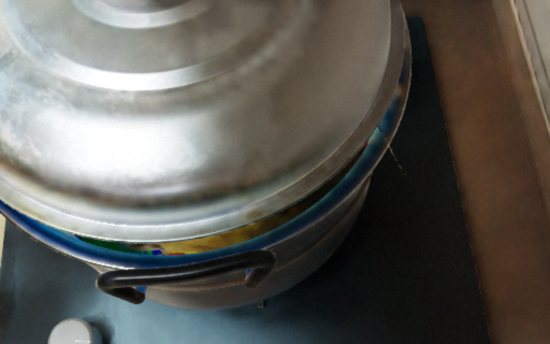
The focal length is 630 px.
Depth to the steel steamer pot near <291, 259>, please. 16.4 inches
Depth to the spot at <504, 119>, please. 25.0 inches
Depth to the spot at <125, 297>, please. 12.4 inches
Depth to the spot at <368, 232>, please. 23.1 inches
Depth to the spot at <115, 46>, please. 12.1 inches
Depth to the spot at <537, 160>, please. 23.8 inches
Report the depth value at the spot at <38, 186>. 12.3 inches
